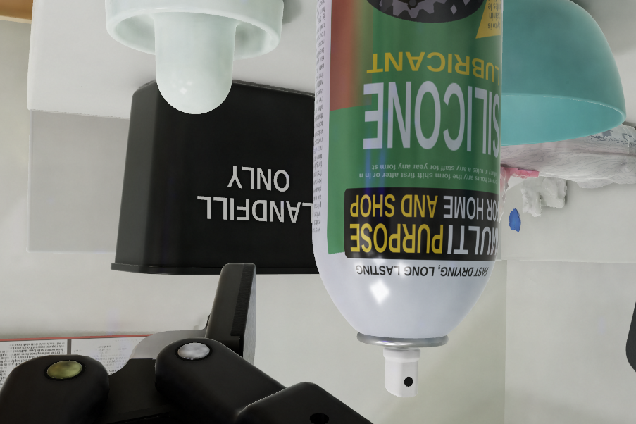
Query: sideways + vertical offset from gripper axis to the citrus juicer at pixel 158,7
Result: The move is 10.7 cm left and 5.2 cm up.
Query: Work out how far left or right the spot at pixel 318,63 is from the claw.
Result: Just about 2.7 cm left.
Query: From the fingertips, how far forward (along the gripper axis) is the citrus juicer?
Result: Still 22.6 cm.
Query: What's the fingertip-to-target distance if the target is the spray can?
Result: Distance is 6.6 cm.
